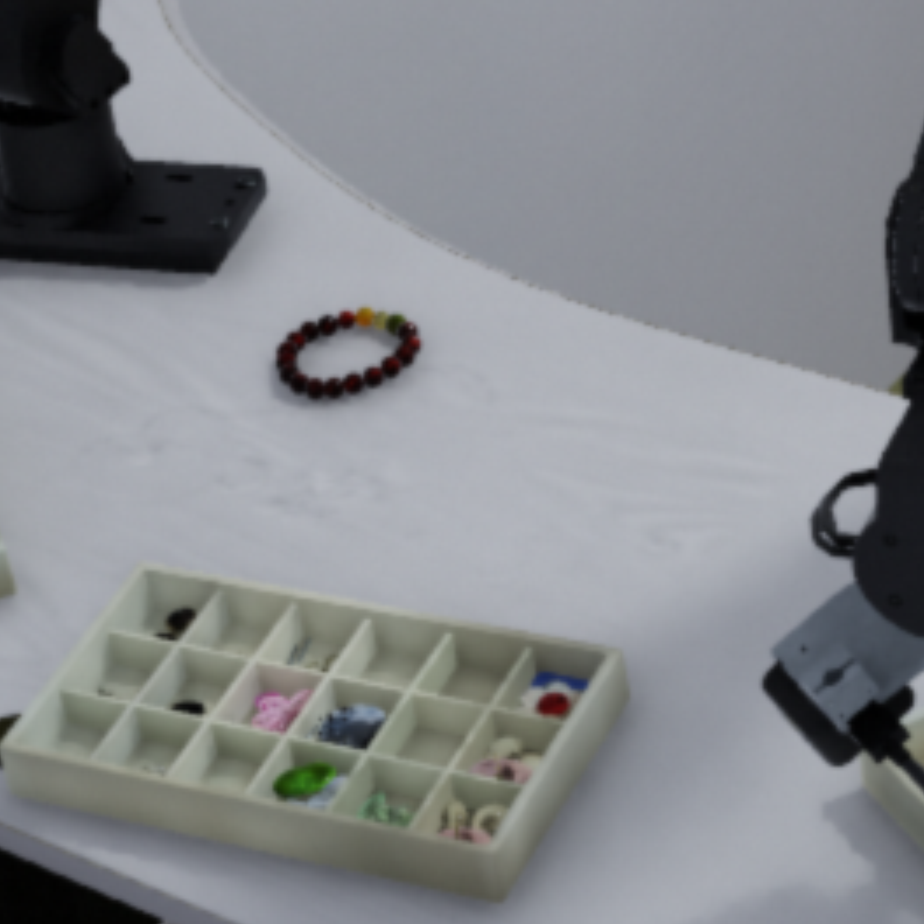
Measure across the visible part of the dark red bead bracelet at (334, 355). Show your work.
Real size ≈ 7.0 cm
Endpoints: (277, 367), (419, 339)
Size in the image = √((419 − 277)² + (367 − 339)²) = 145 px
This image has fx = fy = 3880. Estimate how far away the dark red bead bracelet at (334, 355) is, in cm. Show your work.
Depth = focal length × real size / size in the image = 3880 × 7.0 / 145 = 187.3 cm
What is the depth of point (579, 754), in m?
1.596
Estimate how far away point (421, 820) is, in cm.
156.4
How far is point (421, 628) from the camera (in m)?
1.665
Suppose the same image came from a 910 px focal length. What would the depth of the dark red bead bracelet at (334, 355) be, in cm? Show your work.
Depth = focal length × real size / size in the image = 910 × 7.0 / 145 = 43.9 cm
